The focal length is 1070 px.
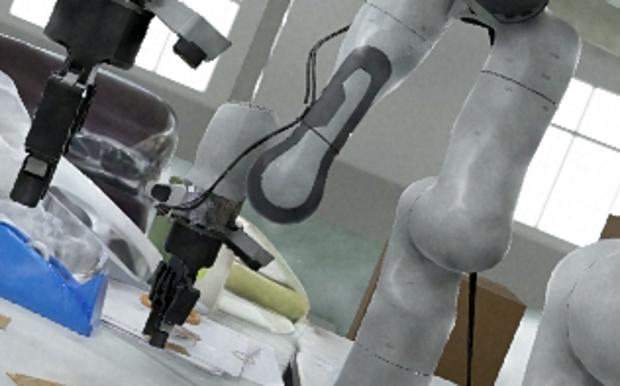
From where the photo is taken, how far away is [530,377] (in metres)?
0.856

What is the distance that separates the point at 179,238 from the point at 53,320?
0.224 metres

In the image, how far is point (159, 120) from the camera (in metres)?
2.331

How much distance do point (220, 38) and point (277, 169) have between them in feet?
1.887

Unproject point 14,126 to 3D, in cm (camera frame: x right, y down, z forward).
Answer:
(-52.6, -11.8, 187.1)

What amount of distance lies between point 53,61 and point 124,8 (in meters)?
1.517

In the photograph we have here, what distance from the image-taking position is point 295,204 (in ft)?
4.438

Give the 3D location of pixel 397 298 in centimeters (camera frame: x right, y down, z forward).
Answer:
(10.9, 13.4, 140.0)

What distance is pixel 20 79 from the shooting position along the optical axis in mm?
2160

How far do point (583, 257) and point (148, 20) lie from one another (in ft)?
1.262

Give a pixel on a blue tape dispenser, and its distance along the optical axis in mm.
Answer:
(0, 255), 1514 mm

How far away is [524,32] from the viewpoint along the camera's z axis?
138.6cm

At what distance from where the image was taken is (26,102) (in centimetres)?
213.4

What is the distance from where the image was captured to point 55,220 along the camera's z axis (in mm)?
1806

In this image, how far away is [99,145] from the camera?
2.151 m
